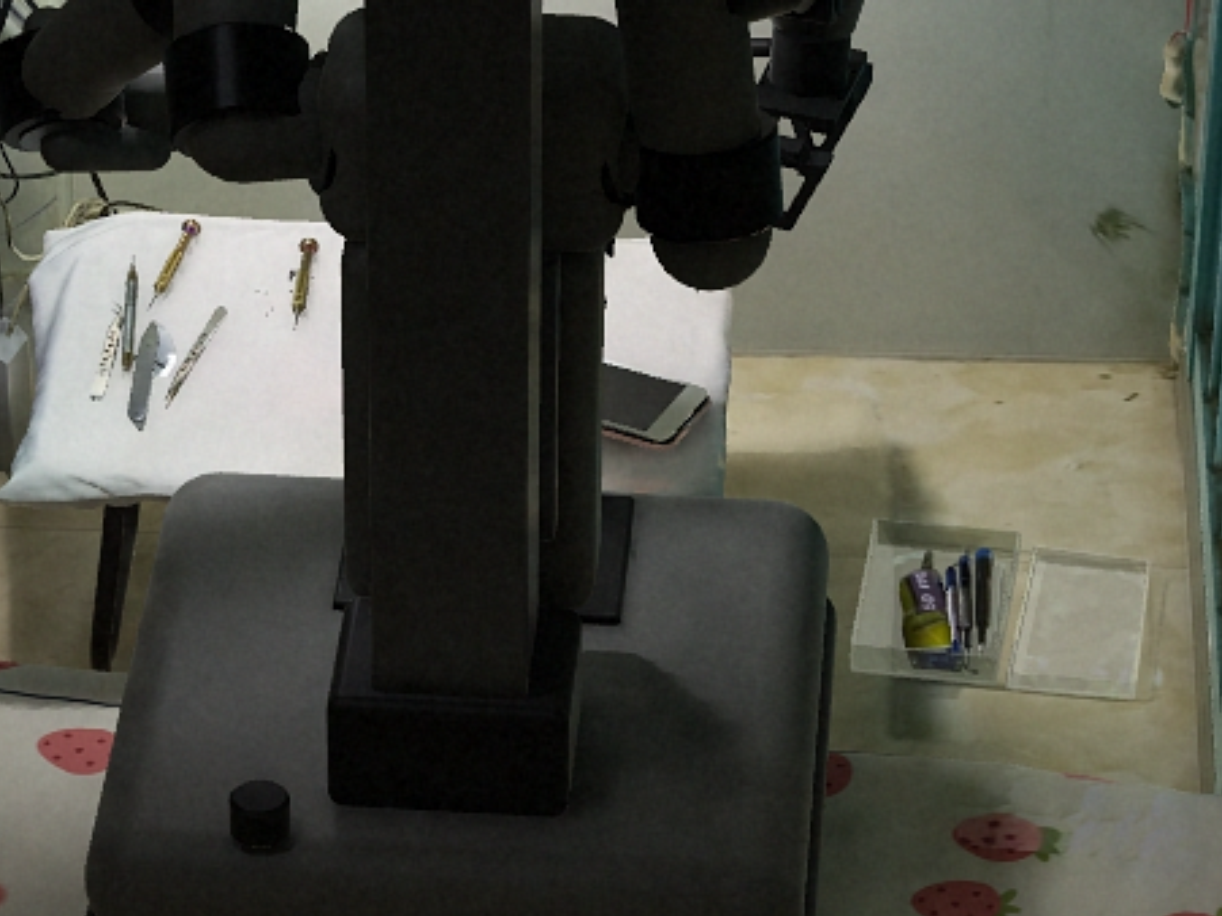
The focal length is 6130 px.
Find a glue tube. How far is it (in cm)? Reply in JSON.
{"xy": [925, 627], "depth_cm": 467.9}
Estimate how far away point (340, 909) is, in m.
4.010
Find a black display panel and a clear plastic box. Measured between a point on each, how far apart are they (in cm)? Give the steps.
Black display panel: at (629, 394), depth ≈ 451.0 cm
Clear plastic box: at (1058, 638), depth ≈ 468.6 cm
Offset in the image plane ≈ 37.8 cm
Depth offset = 468.6 - 451.0 = 17.6 cm
Distance = √(offset in the image plane² + depth offset²) = √(37.8² + 17.6²) = 41.7 cm
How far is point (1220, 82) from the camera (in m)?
4.766
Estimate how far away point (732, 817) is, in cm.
403.6
